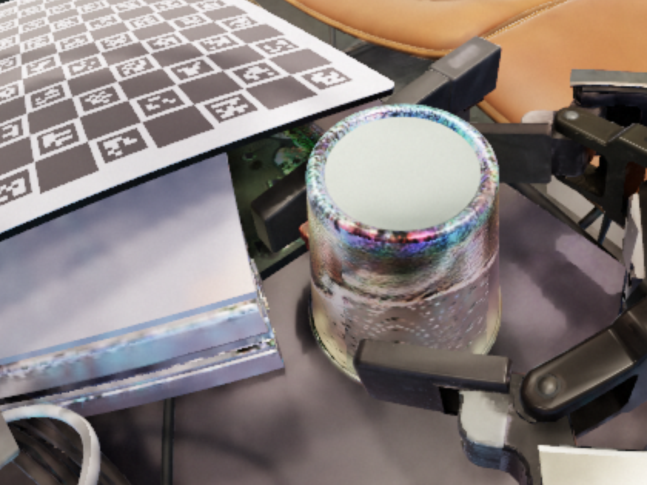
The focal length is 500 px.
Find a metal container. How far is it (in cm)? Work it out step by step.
Location: (376, 183)
Edge pixels: (309, 246), (498, 241)
Size in pixels = √((498 − 309)² + (246 − 241)²) = 189 px
Physical size ≈ 5.3 cm
Depth = focal length × physical size / size in pixels = 500 × 5.3 / 189 = 14.0 cm
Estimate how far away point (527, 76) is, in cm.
28.8
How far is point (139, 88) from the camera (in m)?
0.176
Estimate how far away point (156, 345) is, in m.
0.127
